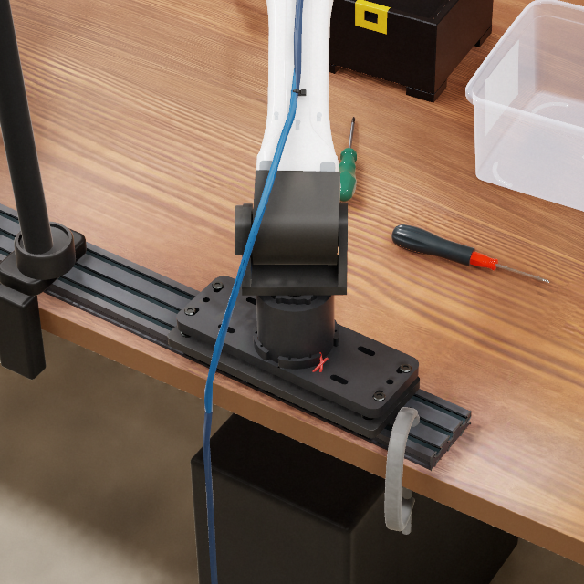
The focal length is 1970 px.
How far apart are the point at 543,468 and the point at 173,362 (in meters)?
0.321

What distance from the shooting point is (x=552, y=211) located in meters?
1.782

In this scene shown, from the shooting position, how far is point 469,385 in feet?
5.286

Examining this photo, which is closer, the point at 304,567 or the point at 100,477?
the point at 304,567

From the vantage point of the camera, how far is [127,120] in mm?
1896

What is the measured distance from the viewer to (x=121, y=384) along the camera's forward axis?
2691mm

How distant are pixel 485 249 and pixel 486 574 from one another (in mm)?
748

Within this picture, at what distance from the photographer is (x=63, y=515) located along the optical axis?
2510 millimetres

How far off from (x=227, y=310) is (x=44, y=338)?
1.275m

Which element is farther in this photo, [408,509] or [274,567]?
[274,567]

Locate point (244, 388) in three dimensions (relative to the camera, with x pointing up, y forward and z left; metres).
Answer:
(-0.079, 1.613, 0.039)

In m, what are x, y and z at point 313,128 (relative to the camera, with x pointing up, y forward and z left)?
(0.128, 1.538, -0.017)

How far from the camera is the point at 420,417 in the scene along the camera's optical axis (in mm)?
1563

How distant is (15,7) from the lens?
2.051 meters

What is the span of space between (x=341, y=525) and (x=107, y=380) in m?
0.835

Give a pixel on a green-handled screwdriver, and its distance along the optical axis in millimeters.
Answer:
[347, 153], 1828 millimeters

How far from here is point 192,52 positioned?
6.507ft

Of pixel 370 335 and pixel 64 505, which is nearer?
pixel 370 335
